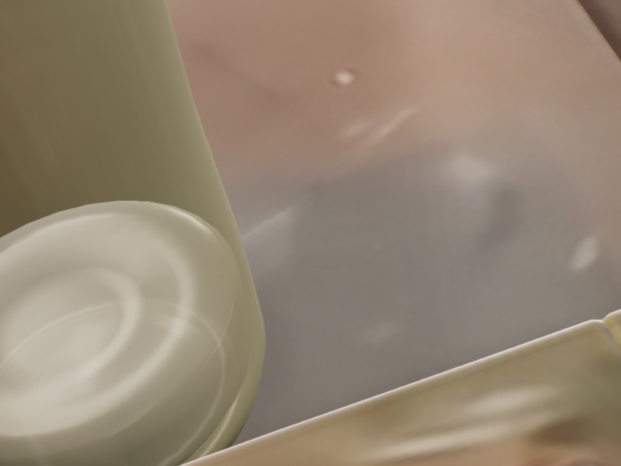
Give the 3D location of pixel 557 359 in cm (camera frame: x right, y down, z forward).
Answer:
(4.3, 2.2, 30.0)

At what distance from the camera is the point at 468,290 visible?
1.184 ft

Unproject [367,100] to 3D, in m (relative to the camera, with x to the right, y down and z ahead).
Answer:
(0.014, -0.032, 0.415)

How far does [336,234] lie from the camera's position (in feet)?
1.258

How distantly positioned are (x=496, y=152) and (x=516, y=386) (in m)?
0.103

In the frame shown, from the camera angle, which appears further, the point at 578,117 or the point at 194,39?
the point at 194,39

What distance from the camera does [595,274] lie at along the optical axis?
0.355 meters

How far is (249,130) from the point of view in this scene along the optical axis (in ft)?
1.371

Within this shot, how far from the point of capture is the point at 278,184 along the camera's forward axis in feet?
1.314

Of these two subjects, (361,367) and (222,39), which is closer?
(361,367)

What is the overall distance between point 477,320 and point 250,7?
0.450ft

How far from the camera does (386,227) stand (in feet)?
1.250

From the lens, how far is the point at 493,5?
430mm

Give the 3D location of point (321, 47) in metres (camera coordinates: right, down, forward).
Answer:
(0.003, -0.047, 0.435)

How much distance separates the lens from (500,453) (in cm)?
28.8

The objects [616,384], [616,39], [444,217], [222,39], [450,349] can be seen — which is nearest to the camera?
[616,384]

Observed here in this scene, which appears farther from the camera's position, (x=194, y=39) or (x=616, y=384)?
(x=194, y=39)

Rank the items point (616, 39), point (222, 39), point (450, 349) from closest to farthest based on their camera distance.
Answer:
point (450, 349)
point (616, 39)
point (222, 39)

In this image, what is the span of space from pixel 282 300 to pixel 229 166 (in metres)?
0.050

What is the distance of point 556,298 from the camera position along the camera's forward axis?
1.158 feet

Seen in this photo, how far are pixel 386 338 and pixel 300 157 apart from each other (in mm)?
65

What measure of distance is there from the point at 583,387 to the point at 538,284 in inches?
2.56

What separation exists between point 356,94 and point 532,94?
0.044m
